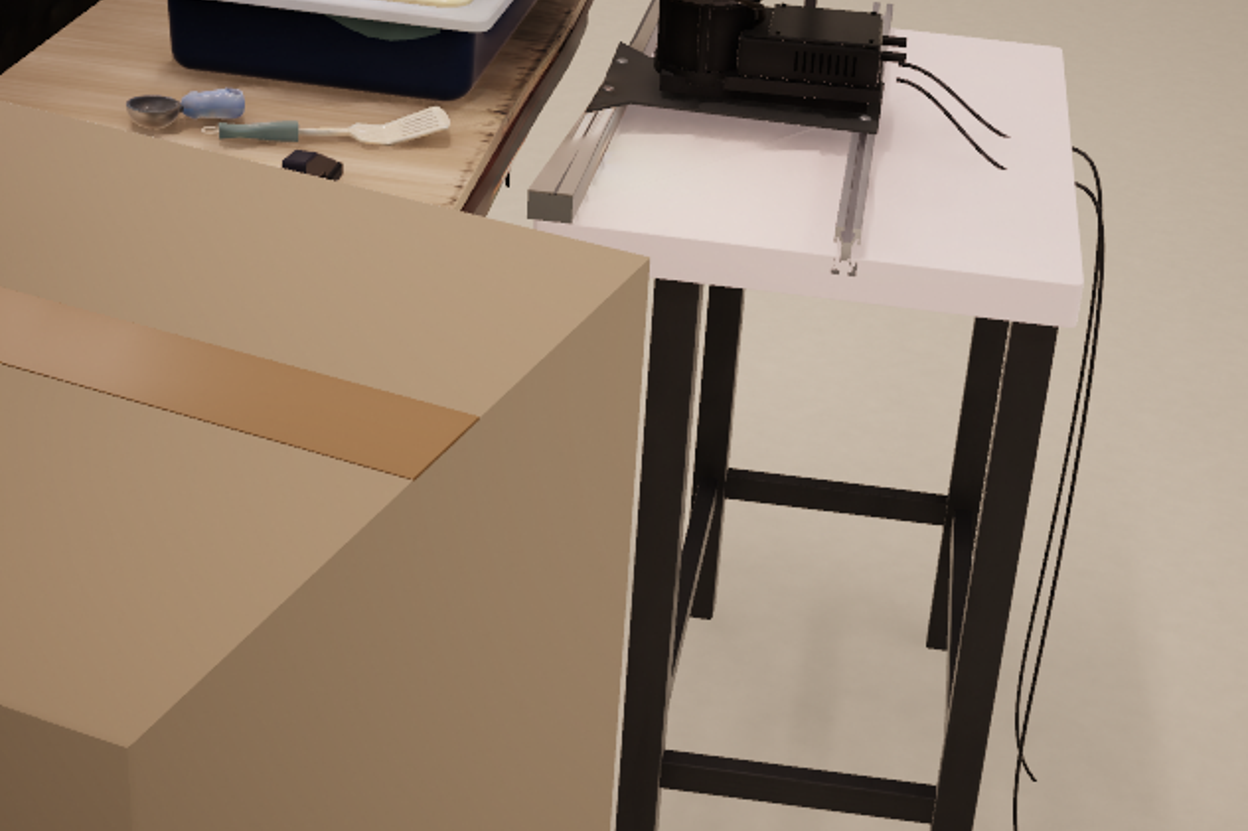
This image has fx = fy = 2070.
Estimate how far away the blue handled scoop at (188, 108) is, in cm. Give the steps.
Real size ≈ 8.6 cm
Edges: (128, 113), (244, 104)
Size in the image = √((244 - 128)² + (113 - 104)²) = 116 px
Depth = focal length · real size / size in the image = 2070 · 8.6 / 116 = 153.5 cm
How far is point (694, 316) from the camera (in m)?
1.625
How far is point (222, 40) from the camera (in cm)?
164.3
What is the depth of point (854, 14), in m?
1.803
